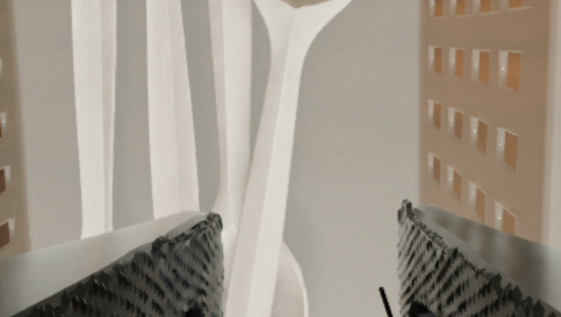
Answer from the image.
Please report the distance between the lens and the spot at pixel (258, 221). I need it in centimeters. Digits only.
18.1
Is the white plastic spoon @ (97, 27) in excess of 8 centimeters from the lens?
Yes.
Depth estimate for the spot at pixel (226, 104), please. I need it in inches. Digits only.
7.2
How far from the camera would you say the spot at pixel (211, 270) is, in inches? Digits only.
3.7
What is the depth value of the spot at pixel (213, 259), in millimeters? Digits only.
94
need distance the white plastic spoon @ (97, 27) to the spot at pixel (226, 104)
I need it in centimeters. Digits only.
3.9
